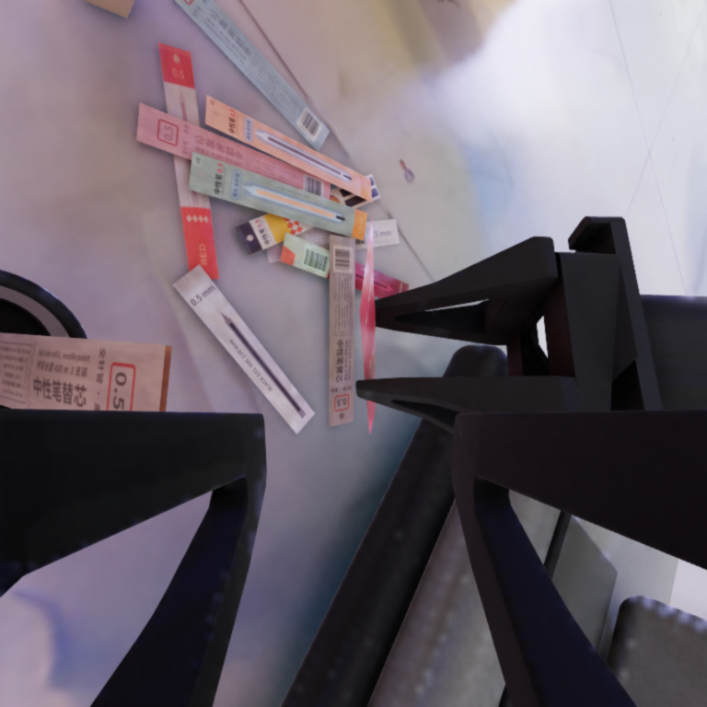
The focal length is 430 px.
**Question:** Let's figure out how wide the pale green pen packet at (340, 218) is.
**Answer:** 1.1 inches.

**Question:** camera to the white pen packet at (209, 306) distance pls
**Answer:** 13.6 inches.

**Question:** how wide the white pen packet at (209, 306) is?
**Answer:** 1.0 inches.

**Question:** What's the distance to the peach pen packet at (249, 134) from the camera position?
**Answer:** 14.2 inches.

